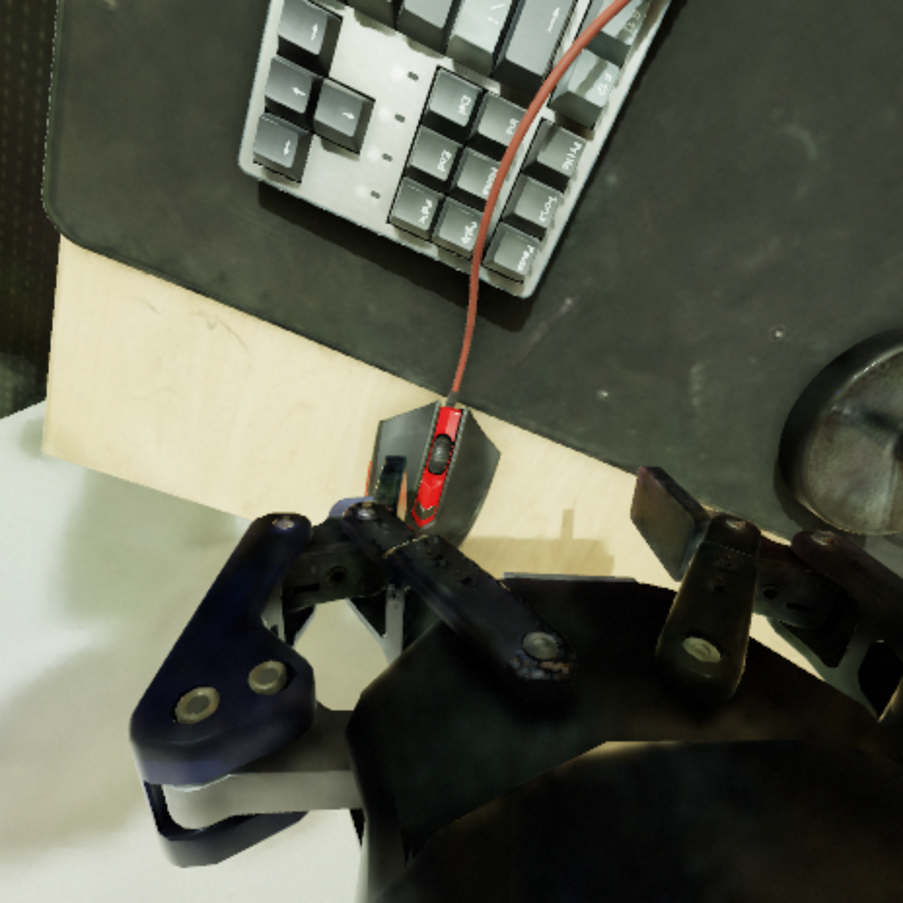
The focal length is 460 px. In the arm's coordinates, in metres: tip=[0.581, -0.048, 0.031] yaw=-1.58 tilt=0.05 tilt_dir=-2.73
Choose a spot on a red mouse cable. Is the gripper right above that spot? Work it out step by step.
Red mouse cable: pixel (485, 218)
Going straight down, the gripper lands at: (492, 397)
Gap right in the picture ≈ -0.015 m
Gap up in the picture ≈ 0.086 m
Picture right, in the arm's axes = (cos(yaw), sin(yaw)) = (cos(-1.58), sin(-1.58)) = (-0.009, -1.000)
Picture up, in the arm's axes = (-sin(yaw), cos(yaw)) = (1.000, -0.009)
Move = gap right * picture right + gap up * picture up = -0.015 * (-0.009, -1.000) + 0.086 * (1.000, -0.009) = (0.086, 0.014) m
Target = tip + move = (0.581, -0.048) + (0.086, 0.014) = (0.667, -0.034) m
Distance to move = sqrt(0.086^2 + 0.014^2) = 0.087 m
Lined up (within 0.02 m)? 0.087 >= 0.02, so no
